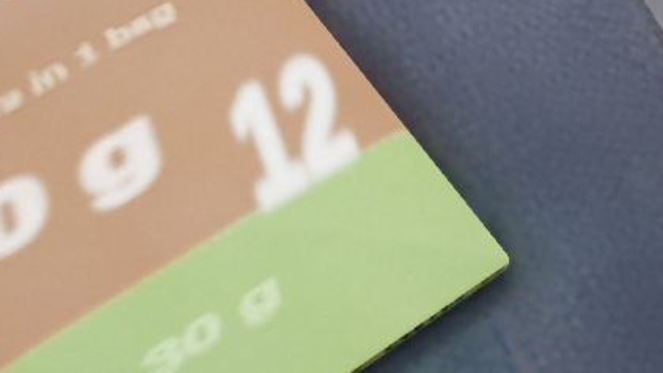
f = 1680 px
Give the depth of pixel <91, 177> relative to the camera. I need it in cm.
~22.7cm
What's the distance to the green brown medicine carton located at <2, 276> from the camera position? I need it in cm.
~22.0cm
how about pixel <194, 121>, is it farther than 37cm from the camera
no
